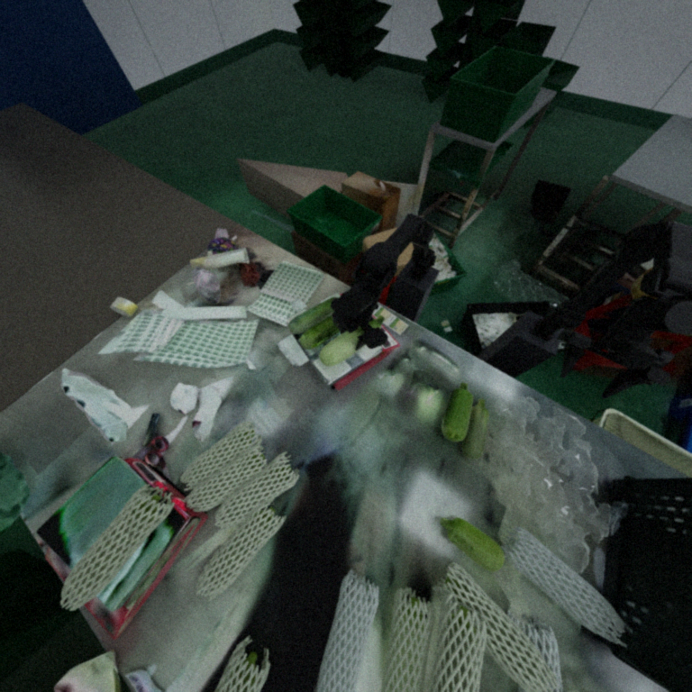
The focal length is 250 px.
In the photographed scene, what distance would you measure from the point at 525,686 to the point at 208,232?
5.823 feet

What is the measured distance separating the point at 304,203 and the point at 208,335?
1357 mm

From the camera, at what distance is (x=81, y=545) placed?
588mm

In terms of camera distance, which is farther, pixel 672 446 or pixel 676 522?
pixel 672 446

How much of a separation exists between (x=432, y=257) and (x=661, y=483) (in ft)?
2.862

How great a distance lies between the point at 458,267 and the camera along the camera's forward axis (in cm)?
192.0

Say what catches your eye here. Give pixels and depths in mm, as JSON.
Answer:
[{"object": "clear wrap", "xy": [560, 504], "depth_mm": 696}, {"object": "netted gourd", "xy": [455, 637], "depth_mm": 499}, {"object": "netted courgette", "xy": [248, 501], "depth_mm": 664}, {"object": "plastic crate", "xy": [330, 213], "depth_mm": 1997}]

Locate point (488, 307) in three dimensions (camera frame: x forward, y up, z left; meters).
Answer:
(1.758, 0.269, -1.004)

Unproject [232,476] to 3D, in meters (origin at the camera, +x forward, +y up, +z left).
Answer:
(0.694, -0.361, 0.316)

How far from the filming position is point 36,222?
4.262ft

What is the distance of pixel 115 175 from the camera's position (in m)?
1.471

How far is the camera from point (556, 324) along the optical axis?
0.872 meters

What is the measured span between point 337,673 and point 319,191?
2280 mm

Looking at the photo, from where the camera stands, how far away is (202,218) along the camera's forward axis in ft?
4.210

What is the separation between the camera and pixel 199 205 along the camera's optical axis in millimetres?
1329

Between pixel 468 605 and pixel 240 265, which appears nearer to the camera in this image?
pixel 468 605

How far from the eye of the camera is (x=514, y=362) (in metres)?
1.068
